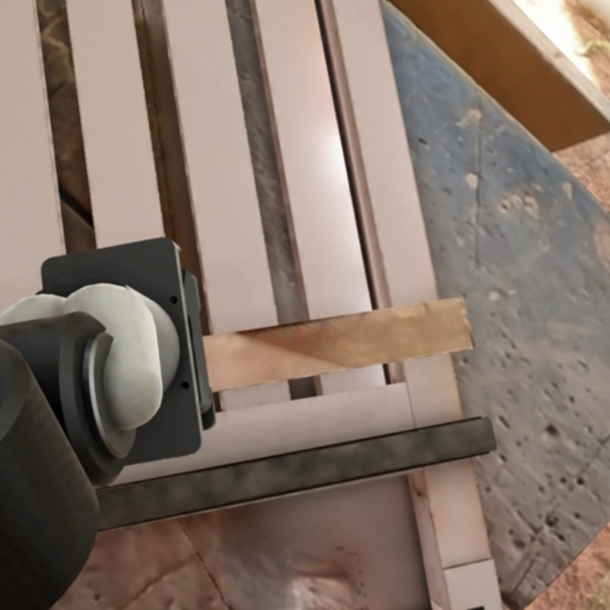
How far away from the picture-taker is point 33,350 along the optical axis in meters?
0.236

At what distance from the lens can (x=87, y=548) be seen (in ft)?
0.674

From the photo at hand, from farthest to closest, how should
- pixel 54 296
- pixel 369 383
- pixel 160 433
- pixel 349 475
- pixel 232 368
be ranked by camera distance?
pixel 369 383 → pixel 349 475 → pixel 232 368 → pixel 160 433 → pixel 54 296

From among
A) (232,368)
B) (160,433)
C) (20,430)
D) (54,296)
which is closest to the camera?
(20,430)

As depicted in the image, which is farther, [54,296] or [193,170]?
[193,170]

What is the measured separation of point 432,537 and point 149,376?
0.320 m

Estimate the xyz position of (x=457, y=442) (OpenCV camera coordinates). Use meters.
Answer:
(0.099, 0.089, 0.502)

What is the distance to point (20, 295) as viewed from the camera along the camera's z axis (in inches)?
19.55

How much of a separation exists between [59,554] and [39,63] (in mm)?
420

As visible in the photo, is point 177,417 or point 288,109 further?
point 288,109

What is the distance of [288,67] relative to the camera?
0.559m

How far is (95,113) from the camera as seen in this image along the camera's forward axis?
1.733ft

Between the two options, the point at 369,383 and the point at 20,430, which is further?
the point at 369,383

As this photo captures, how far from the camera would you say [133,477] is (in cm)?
48.5

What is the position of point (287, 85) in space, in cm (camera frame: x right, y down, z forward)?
(-1.3, -15.8, 55.6)

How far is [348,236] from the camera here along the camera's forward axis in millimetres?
541

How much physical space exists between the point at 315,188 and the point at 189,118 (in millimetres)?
100

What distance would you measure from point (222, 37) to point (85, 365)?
0.378 metres

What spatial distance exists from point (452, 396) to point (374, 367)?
0.058 m

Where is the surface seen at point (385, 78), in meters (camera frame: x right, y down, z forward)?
(0.059, -0.167, 0.568)

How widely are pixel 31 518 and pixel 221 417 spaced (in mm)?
317

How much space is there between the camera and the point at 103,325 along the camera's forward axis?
0.273 metres

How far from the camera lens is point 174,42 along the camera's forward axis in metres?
0.548
